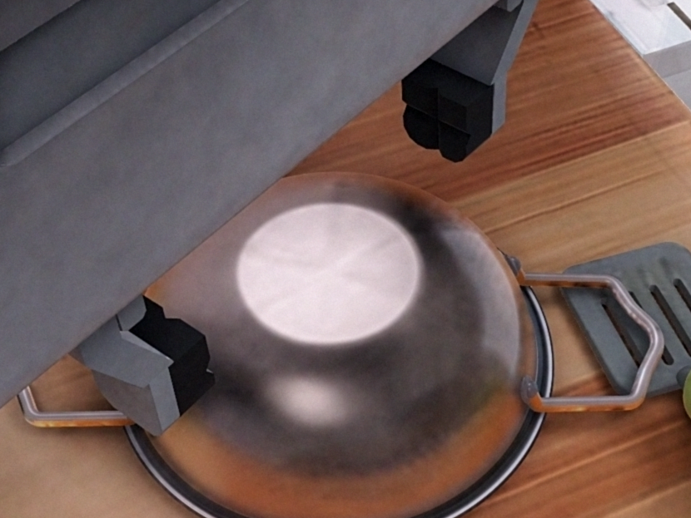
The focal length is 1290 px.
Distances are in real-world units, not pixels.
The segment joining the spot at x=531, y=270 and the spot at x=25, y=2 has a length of 18.0 cm.
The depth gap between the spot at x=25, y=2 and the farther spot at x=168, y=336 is 7.9 cm.
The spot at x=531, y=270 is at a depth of 31.0 cm.
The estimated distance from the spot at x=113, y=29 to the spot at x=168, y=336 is 7.6 cm.
